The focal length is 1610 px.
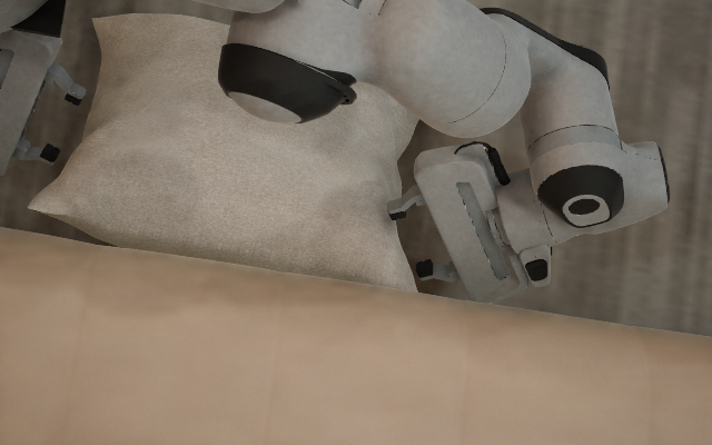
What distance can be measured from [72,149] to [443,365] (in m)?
0.633

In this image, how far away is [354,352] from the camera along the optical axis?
63.81 inches

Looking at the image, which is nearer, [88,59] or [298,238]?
[298,238]

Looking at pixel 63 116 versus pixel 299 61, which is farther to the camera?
pixel 63 116

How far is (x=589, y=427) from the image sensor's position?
1.634 metres

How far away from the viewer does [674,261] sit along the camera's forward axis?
6.892 feet

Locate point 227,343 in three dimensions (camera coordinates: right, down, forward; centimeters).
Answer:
(-12.8, 12.0, 160.2)

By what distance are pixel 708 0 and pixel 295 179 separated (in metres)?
0.716

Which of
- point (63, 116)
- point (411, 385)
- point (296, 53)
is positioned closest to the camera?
point (296, 53)

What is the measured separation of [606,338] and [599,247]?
1.330 ft

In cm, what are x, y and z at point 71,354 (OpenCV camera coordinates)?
(-27.8, 12.9, 157.5)

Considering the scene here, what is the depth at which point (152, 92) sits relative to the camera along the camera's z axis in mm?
1827

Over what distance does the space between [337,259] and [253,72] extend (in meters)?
0.438

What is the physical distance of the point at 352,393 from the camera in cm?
160.7

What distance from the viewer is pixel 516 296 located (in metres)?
2.064

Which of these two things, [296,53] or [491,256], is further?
[491,256]

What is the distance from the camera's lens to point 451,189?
67.69 inches

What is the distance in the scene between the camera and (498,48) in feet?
4.629

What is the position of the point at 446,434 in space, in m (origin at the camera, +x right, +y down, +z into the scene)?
(0.091, 0.212, 1.612)

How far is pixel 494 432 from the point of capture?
161.9 centimetres

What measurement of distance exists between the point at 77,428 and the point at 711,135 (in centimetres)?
99.0

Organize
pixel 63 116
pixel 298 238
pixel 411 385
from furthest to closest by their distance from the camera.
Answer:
pixel 63 116 → pixel 298 238 → pixel 411 385

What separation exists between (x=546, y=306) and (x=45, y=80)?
2.312 feet
